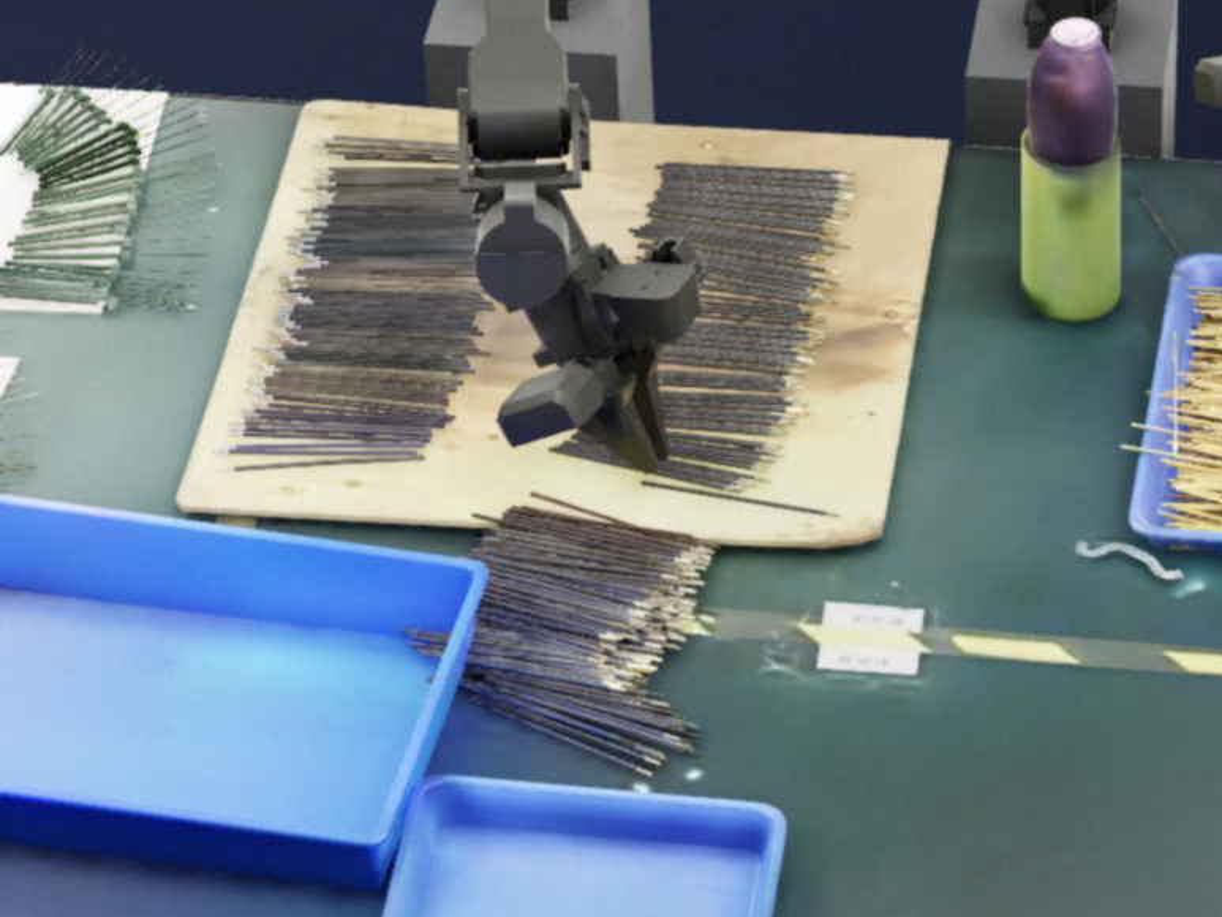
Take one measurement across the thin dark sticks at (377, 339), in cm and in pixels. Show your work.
Physical size ≈ 13.6 cm
Edge pixels: (272, 333), (475, 345)
Size in the image = √((475 - 272)² + (345 - 333)²) = 203 px
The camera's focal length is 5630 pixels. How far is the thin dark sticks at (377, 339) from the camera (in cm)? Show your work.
Distance from the camera = focal length · physical size / size in the image = 5630 · 13.6 / 203 = 377.2 cm
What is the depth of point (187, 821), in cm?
329.3
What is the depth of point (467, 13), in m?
4.053
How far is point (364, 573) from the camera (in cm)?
348.9
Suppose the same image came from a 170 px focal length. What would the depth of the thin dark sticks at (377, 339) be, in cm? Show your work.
Distance from the camera = focal length · physical size / size in the image = 170 · 13.6 / 203 = 11.4 cm
